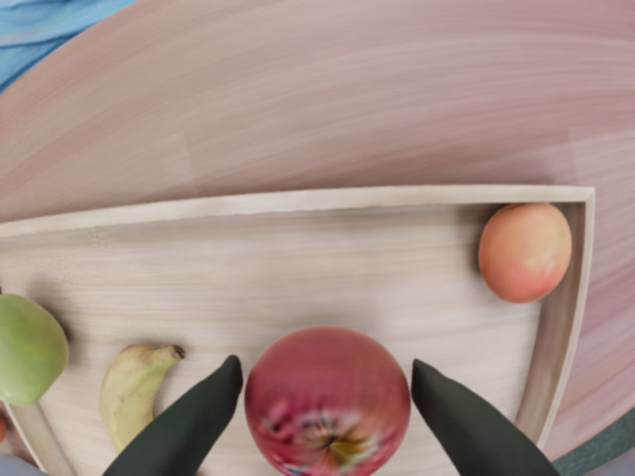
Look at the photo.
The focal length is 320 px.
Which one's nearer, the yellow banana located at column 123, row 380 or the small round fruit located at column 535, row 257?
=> small round fruit
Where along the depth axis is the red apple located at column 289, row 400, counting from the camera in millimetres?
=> 107
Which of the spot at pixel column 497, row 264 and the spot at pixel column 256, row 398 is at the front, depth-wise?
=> spot at pixel column 256, row 398
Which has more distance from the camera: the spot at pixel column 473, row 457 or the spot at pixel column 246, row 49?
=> spot at pixel column 246, row 49
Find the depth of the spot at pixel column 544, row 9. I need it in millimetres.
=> 144
